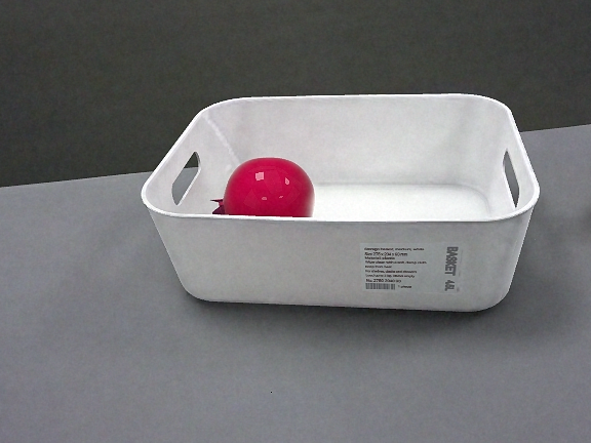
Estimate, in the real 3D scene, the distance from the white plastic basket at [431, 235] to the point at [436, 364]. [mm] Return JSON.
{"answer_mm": 88}
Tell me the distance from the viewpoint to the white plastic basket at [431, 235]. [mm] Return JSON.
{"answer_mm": 344}
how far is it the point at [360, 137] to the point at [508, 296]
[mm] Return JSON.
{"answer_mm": 207}
